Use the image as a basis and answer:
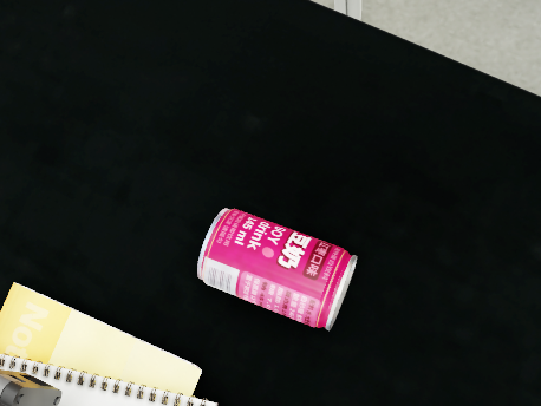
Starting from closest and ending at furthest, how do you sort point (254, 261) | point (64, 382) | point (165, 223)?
point (254, 261) < point (64, 382) < point (165, 223)

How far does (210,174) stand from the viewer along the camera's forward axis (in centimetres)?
50.0

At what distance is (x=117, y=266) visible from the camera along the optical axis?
19.43 inches

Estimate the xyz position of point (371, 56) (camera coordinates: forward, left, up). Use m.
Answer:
(0.504, -0.069, 0.101)

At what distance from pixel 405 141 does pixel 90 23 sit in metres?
0.251

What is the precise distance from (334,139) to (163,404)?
0.683 ft

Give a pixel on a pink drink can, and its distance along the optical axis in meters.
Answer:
[264,273], 0.428 meters

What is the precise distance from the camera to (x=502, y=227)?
0.469m

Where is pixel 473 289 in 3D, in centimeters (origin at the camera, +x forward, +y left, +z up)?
(46.2, -12.5, -5.4)

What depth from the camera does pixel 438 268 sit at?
0.467 meters

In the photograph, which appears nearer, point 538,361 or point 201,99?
point 538,361

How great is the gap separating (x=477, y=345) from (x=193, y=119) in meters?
0.240

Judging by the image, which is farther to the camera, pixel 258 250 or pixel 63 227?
pixel 63 227

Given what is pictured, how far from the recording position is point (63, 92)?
528 millimetres

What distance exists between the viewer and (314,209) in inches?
19.11

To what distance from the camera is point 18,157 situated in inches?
20.53

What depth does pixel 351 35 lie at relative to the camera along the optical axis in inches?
20.06

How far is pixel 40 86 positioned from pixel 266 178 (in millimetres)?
189
